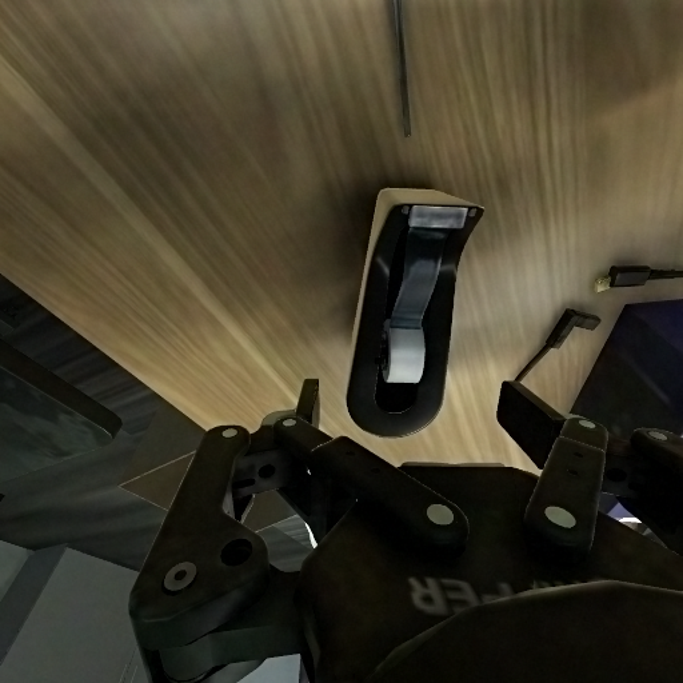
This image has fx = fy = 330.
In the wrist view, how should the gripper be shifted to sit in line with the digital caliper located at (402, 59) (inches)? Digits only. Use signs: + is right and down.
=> (-0.2, -5.9)
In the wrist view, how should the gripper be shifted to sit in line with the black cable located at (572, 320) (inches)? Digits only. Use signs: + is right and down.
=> (5.3, -0.5)
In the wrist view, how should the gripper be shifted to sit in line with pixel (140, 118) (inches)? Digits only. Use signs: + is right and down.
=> (-5.3, -5.1)
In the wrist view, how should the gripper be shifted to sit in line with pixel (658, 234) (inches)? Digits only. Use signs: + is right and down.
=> (6.6, -2.9)
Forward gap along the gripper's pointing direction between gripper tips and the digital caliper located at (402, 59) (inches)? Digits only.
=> 1.1
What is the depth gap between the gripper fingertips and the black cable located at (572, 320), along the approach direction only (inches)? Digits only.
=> 3.0
